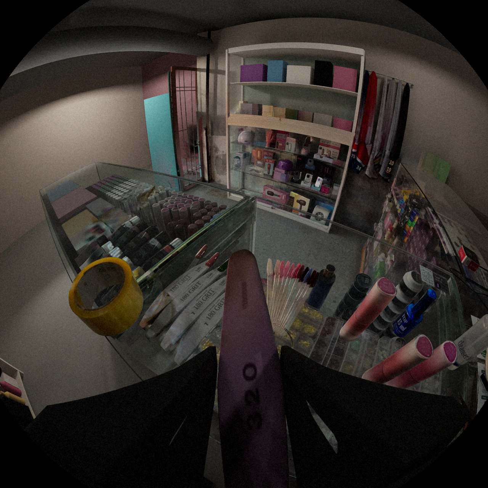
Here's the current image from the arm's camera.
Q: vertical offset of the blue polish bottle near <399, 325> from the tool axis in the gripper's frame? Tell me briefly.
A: The gripper should go 7.1 centimetres down.
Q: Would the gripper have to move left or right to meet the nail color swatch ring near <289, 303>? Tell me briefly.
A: Confirmed: right.
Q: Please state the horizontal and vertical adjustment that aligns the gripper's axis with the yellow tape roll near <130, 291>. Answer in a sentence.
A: The gripper should go 14.2 centimetres to the left and 2.0 centimetres down.
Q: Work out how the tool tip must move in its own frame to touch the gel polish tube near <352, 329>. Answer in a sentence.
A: Move 12.3 centimetres to the right, 5.8 centimetres down and 10.3 centimetres forward.
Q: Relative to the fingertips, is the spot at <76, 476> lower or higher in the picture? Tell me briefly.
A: The spot at <76, 476> is lower in the picture.
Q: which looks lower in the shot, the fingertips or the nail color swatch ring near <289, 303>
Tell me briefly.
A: In the shot, the fingertips appear lower than the nail color swatch ring near <289, 303>.
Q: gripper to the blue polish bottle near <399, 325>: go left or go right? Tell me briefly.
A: Right, that's it.
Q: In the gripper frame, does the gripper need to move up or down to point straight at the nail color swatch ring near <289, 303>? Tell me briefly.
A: It's down.
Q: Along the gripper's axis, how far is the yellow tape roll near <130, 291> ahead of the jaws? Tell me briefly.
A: About 12.9 centimetres, forward only.
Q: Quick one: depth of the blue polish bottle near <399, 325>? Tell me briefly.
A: Depth: 19.8 centimetres.
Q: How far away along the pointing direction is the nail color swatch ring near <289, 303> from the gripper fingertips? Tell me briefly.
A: Close to 16.5 centimetres.
